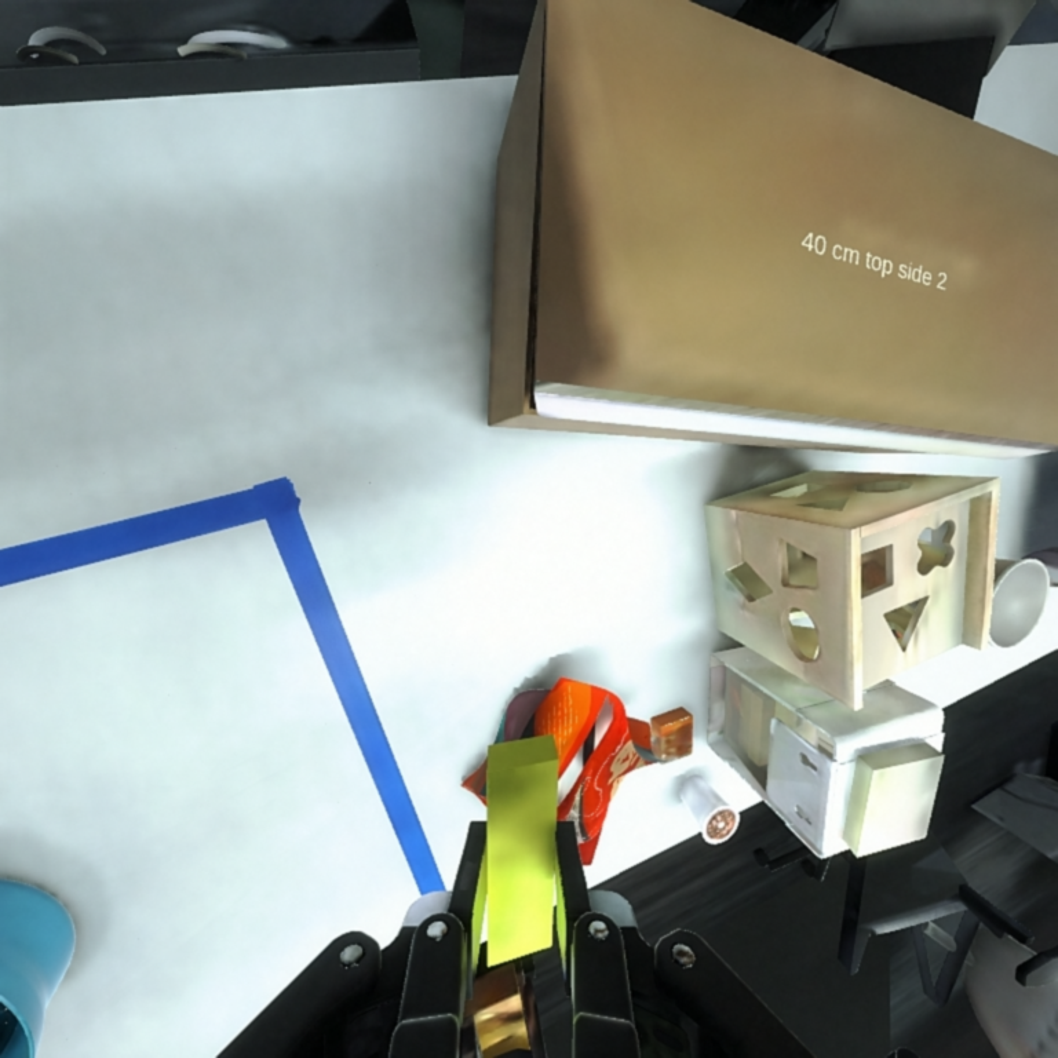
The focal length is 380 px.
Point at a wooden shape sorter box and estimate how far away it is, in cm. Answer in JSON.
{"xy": [806, 548], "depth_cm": 28.5}
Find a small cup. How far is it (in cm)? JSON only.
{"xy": [722, 821], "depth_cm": 40.9}
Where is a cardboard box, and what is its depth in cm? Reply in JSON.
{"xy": [646, 205], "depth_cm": 18.4}
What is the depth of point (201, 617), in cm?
29.0
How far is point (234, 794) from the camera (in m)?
0.32
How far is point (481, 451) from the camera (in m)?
0.32
